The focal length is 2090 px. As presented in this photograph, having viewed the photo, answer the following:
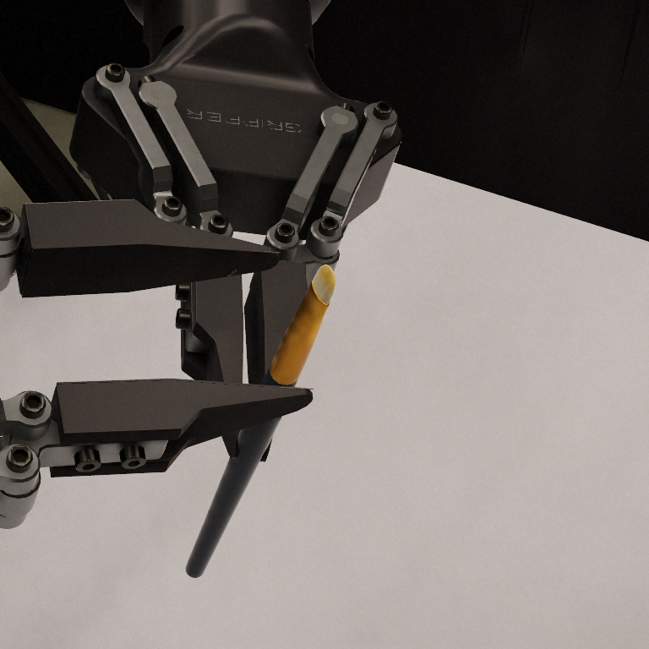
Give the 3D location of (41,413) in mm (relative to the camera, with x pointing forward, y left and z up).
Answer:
(440, 60, -19)

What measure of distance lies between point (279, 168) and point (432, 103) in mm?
1578

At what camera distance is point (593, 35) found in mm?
2040

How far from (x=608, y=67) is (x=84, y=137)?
1.512 m

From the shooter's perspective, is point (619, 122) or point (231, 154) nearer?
point (231, 154)

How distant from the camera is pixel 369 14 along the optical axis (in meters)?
2.155

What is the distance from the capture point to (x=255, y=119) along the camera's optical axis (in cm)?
59.2

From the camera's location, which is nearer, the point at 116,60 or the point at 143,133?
the point at 143,133

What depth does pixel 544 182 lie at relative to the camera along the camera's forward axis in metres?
2.117

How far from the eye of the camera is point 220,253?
483 millimetres

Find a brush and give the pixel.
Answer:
[257, 436]

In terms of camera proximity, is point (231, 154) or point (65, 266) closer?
point (65, 266)

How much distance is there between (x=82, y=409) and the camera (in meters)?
0.446

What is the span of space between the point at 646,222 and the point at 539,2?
24.2 centimetres

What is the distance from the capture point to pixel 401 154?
2.195 metres

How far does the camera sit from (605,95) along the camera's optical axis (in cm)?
205.8

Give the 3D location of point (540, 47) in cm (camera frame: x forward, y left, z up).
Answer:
(204.6, -21.1, 27.1)

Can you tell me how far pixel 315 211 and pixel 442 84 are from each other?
155.7 cm
